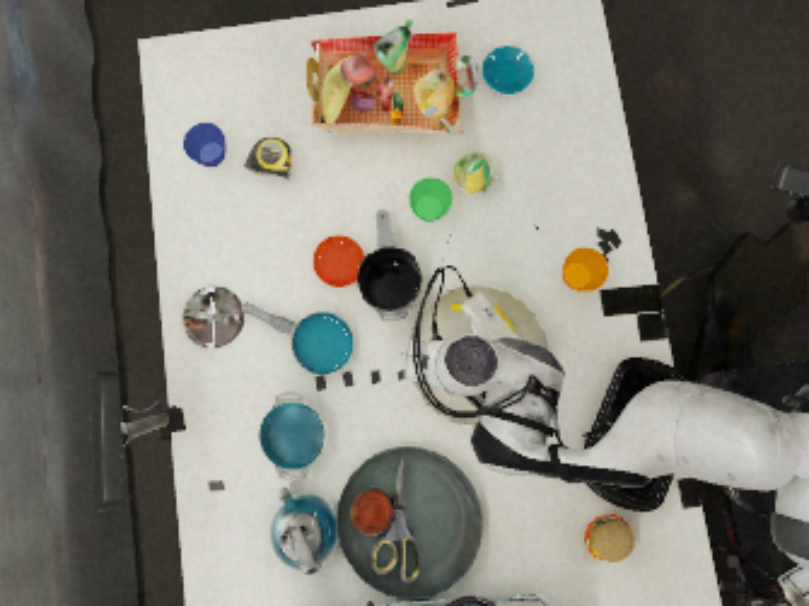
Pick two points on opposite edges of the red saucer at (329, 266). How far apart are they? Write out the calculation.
Actual size ≈ 9.4 cm
Opposite edges: (329, 284), (345, 237)
Size in pixels = √((345 - 329)² + (284 - 237)²) = 50 px
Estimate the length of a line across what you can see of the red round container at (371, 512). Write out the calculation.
Actual size ≈ 8.0 cm
Opposite edges: (371, 487), (371, 535)
Size in pixels = 535 - 487 = 48 px
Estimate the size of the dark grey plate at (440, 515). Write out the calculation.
Actual size ≈ 25.0 cm
Opposite edges: (409, 447), (409, 598)
Size in pixels = 598 - 447 = 151 px
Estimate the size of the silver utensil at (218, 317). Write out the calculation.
Actual size ≈ 11.6 cm
Opposite edges: (181, 317), (243, 317)
Size in pixels = 243 - 181 = 62 px
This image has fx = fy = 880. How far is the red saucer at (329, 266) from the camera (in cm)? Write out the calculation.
Depth = focal length × actual size / size in pixels = 880 × 9.4 / 50 = 165.4 cm
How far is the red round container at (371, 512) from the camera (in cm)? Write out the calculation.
Depth = focal length × actual size / size in pixels = 880 × 8.0 / 48 = 146.7 cm
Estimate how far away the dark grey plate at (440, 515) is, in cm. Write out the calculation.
Depth = focal length × actual size / size in pixels = 880 × 25.0 / 151 = 145.7 cm
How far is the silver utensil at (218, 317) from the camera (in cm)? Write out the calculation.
Depth = focal length × actual size / size in pixels = 880 × 11.6 / 62 = 164.6 cm
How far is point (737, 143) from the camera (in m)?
2.422
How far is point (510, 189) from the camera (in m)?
1.656
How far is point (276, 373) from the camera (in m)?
1.614
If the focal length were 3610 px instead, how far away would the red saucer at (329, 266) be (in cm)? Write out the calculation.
Depth = focal length × actual size / size in pixels = 3610 × 9.4 / 50 = 678.7 cm
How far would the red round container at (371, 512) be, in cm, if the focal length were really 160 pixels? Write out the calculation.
Depth = focal length × actual size / size in pixels = 160 × 8.0 / 48 = 26.7 cm
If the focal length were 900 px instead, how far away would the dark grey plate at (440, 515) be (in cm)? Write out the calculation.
Depth = focal length × actual size / size in pixels = 900 × 25.0 / 151 = 149.0 cm
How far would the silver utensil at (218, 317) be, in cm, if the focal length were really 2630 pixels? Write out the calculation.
Depth = focal length × actual size / size in pixels = 2630 × 11.6 / 62 = 492.1 cm
